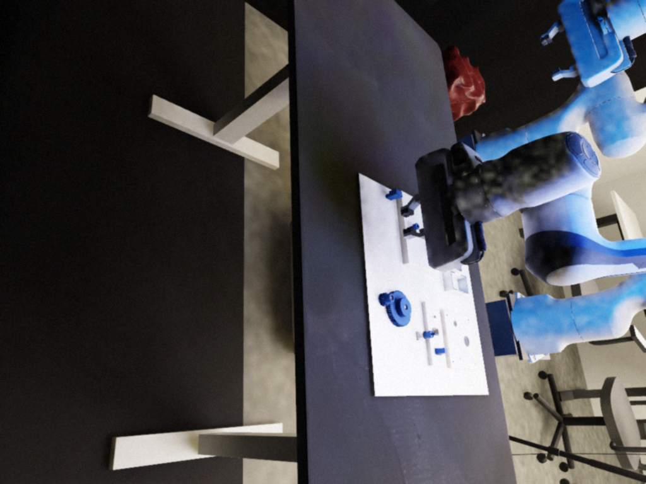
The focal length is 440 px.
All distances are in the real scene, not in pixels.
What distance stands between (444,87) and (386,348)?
0.85 meters

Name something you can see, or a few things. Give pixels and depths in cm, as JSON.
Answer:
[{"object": "large blue gear", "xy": [402, 315], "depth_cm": 74.2}]

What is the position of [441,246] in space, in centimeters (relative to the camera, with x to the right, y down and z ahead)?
(18.5, 0.7, 68.2)

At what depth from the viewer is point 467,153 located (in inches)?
26.37

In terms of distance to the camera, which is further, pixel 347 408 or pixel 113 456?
pixel 113 456

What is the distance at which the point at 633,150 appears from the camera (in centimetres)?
105.8

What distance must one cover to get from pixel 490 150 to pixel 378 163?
1.804 feet

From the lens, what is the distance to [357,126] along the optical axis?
2.787 feet

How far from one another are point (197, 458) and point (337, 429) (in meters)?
0.75

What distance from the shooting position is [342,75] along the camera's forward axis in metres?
0.86

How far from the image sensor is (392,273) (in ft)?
2.58

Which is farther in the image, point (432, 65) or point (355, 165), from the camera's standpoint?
point (432, 65)

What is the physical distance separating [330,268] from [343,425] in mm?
225

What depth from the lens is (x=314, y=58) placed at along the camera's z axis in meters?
0.81

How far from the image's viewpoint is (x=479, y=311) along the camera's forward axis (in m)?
1.01

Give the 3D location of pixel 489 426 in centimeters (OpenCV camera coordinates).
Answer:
(34.3, 37.9, 89.8)

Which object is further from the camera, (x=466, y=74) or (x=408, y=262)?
(x=466, y=74)

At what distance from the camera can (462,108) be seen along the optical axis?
1.86 meters
